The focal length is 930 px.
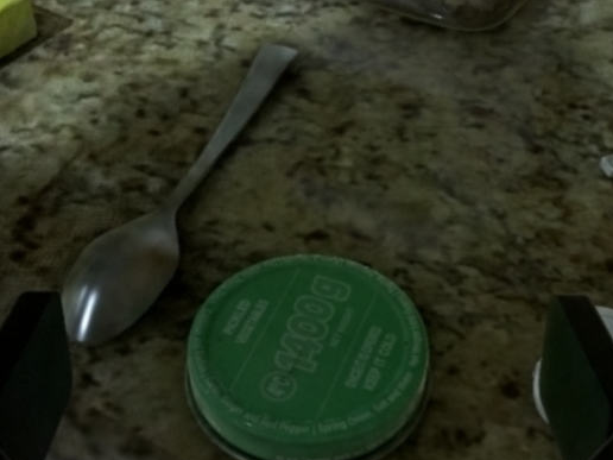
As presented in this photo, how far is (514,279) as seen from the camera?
0.311 m

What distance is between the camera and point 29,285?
1.018ft

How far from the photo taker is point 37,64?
15.89 inches

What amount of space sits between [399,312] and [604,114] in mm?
151

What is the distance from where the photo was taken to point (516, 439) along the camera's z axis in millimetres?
266

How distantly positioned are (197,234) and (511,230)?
11.1 centimetres

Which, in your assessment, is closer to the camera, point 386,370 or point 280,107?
point 386,370

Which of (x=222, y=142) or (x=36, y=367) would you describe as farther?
(x=222, y=142)

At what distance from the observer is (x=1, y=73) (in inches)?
15.72

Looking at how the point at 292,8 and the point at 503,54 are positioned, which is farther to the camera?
the point at 292,8

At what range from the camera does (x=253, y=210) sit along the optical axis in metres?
0.336

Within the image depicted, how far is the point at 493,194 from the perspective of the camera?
342mm

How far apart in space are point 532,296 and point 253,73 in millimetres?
155

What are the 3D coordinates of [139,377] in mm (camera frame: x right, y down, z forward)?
(-51, 45, 283)

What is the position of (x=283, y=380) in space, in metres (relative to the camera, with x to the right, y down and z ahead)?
(-0.007, 0.043, 0.262)

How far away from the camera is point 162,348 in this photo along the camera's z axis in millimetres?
291

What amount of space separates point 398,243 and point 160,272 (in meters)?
0.083
